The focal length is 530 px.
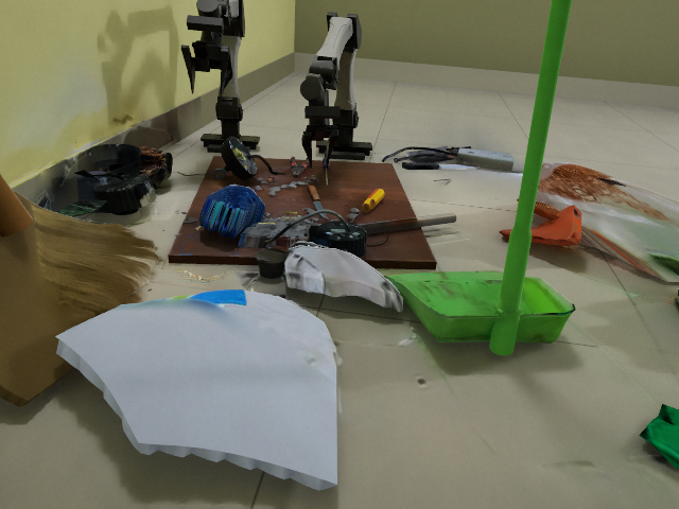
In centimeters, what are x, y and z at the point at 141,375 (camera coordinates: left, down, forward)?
(26.4, 16.2, 70.7)

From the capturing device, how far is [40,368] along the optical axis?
0.764 m

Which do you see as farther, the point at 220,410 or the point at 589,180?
the point at 589,180

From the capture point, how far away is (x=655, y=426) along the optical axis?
75.6 centimetres

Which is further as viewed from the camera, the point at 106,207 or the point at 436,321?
the point at 106,207

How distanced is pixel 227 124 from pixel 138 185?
619 millimetres

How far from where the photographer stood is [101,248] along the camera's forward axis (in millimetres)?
1111

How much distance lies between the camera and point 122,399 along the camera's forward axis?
669 mm

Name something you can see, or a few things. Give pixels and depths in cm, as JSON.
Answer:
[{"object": "white bag", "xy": [211, 393], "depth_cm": 70.0}, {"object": "green dustpan", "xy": [528, 312], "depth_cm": 102.5}]

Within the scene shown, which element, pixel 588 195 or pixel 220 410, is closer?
pixel 220 410

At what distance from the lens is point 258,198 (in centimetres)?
127.3

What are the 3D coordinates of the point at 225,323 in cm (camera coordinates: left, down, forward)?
(18.1, 11.0, 84.0)

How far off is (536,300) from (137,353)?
2.397ft

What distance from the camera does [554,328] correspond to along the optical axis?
906 mm

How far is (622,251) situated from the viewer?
122.6 centimetres

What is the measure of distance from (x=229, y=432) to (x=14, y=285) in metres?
0.487

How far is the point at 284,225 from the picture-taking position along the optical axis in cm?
123.8

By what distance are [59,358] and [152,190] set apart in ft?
1.990
